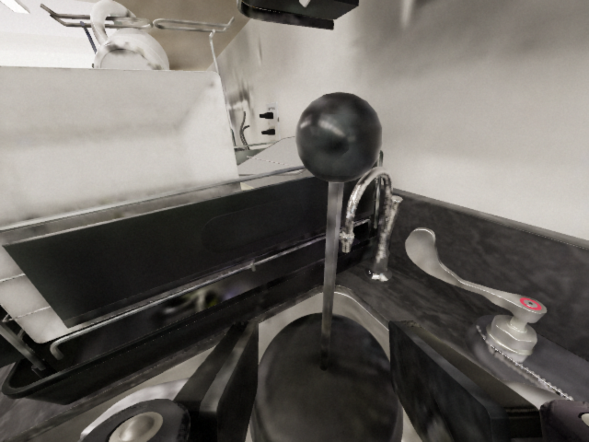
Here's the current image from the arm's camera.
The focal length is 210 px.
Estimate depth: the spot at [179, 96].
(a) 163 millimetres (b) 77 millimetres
(a) 163 millimetres

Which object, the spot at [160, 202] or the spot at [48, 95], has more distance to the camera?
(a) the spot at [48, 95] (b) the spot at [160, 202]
(b) the spot at [160, 202]

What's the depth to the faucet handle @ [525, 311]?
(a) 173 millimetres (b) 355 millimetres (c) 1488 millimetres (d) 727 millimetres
(a) 173 millimetres

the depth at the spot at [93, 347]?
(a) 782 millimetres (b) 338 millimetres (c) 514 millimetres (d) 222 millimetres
(d) 222 millimetres

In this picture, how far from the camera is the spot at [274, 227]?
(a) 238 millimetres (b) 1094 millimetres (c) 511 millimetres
(a) 238 millimetres

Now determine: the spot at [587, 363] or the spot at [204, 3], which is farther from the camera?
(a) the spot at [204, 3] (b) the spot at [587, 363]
(a) the spot at [204, 3]

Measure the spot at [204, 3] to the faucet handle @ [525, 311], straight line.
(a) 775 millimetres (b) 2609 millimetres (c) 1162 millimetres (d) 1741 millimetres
(a) 775 millimetres

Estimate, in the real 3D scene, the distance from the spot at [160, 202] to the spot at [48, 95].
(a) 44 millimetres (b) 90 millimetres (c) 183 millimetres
(b) 90 millimetres

